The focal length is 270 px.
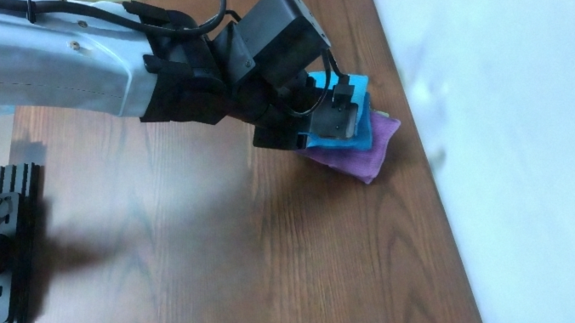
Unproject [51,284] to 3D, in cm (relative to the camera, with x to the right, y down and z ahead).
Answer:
(-39.4, 20.3, 39.0)

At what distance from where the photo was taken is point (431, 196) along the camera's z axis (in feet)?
1.766

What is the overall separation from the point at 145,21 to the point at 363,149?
1.153ft

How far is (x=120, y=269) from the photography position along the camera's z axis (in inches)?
16.28

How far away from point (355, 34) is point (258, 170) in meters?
0.394

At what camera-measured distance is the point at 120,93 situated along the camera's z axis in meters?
0.170

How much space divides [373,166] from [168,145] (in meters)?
0.376

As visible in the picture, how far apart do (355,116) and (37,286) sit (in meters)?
0.558

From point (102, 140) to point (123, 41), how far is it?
41.5 cm

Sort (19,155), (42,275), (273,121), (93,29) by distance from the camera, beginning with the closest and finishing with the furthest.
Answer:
1. (93,29)
2. (273,121)
3. (42,275)
4. (19,155)

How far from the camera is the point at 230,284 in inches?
17.01

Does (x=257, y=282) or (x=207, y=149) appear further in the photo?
(x=207, y=149)

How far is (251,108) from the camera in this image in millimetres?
279

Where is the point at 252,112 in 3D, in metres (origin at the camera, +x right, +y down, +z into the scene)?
(-0.040, -0.052, 0.286)

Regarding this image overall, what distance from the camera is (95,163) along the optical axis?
1.539 ft

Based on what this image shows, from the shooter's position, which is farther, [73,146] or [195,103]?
[73,146]

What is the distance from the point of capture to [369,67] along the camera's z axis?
625 millimetres

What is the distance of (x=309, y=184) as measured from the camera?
513 millimetres

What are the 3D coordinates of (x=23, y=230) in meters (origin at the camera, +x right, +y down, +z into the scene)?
(-0.445, 0.115, 0.394)

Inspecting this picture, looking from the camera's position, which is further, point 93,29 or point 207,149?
point 207,149

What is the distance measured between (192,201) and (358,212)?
30.6 centimetres

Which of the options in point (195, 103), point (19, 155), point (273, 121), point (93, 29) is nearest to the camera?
point (93, 29)

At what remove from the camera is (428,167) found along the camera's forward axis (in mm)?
559
